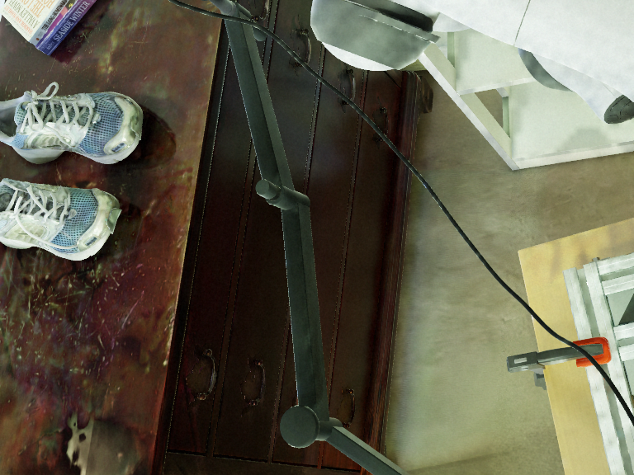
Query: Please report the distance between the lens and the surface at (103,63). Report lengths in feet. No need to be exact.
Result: About 5 feet.
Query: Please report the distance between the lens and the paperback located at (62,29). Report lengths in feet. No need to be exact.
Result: About 5 feet.
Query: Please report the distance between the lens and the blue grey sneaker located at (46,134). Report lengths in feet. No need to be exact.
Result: About 4 feet.
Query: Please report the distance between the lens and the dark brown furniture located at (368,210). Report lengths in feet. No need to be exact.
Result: About 6 feet.
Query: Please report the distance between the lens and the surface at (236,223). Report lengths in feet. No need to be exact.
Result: About 5 feet.
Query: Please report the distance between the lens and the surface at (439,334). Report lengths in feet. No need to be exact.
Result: About 6 feet.
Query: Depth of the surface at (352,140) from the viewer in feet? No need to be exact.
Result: About 6 feet.
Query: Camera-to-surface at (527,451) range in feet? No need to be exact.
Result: About 6 feet.
